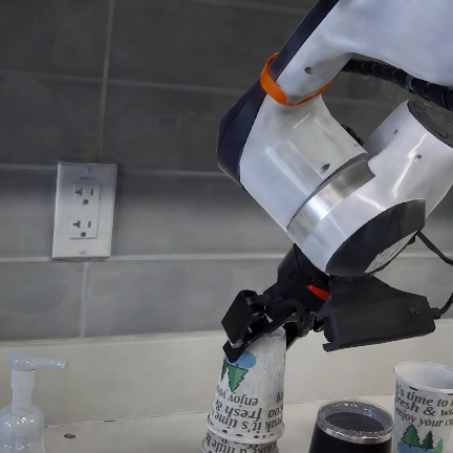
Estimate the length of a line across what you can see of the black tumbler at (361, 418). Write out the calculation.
Real span ≈ 7.8 cm
Opposite edges: (319, 409), (393, 425)
Apparent span = √((393 - 319)² + (425 - 409)²) = 76 px
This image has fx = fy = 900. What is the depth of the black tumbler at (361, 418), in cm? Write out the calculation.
Depth = focal length · real span / apparent span = 900 · 7.8 / 76 = 92.4 cm
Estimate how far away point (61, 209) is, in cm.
103.0
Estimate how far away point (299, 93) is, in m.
0.697
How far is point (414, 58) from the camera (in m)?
0.570
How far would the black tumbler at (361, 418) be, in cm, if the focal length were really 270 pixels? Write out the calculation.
Depth = focal length · real span / apparent span = 270 · 7.8 / 76 = 27.7 cm
